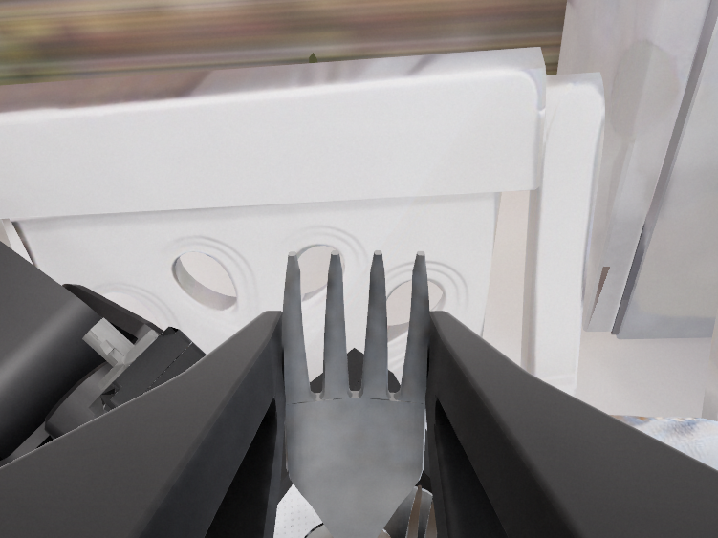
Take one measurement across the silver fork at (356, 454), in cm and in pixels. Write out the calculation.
True size ~ 2.4 cm
Edges: (286, 454), (424, 454)
Size in pixels = 424 - 286 = 138 px
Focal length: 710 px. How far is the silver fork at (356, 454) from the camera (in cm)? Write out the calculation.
Depth = focal length * true size / size in pixels = 710 * 2.4 / 138 = 12.3 cm
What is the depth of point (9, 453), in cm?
24.2
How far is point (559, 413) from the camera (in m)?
0.066
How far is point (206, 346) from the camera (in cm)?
45.4
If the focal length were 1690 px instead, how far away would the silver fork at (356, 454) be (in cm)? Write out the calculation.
Depth = focal length * true size / size in pixels = 1690 * 2.4 / 138 = 29.4 cm
